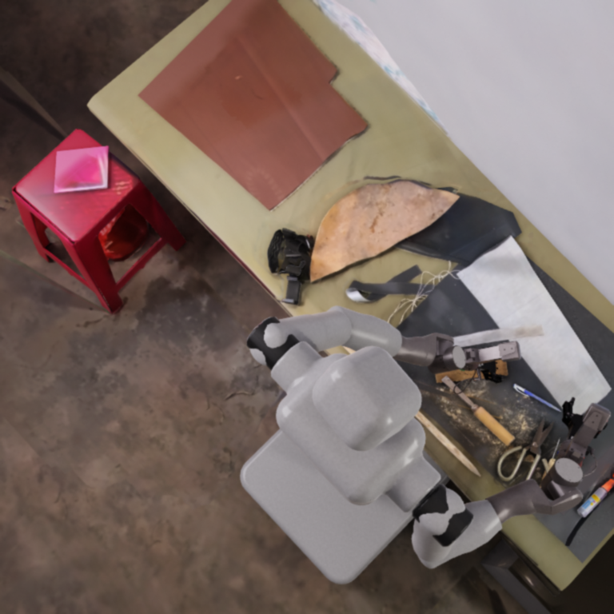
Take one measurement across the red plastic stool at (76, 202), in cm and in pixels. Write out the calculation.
True size ≈ 50.7 cm
Endpoints: (38, 163), (141, 269)
Apparent size = sqrt((141 - 38)^2 + (269 - 163)^2) = 148 px
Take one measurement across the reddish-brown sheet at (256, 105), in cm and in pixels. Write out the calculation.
True size ≈ 49.8 cm
Endpoints: (207, 155), (316, 46)
Apparent size = sqrt((316 - 207)^2 + (155 - 46)^2) = 154 px
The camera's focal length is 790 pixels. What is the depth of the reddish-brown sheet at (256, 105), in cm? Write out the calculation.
Depth = focal length * true size / apparent size = 790 * 49.8 / 154 = 255.5 cm
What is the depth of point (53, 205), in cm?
244.3
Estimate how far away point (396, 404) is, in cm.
128.9
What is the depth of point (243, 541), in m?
2.62
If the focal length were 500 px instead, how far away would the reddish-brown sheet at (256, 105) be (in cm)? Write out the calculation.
Depth = focal length * true size / apparent size = 500 * 49.8 / 154 = 161.7 cm
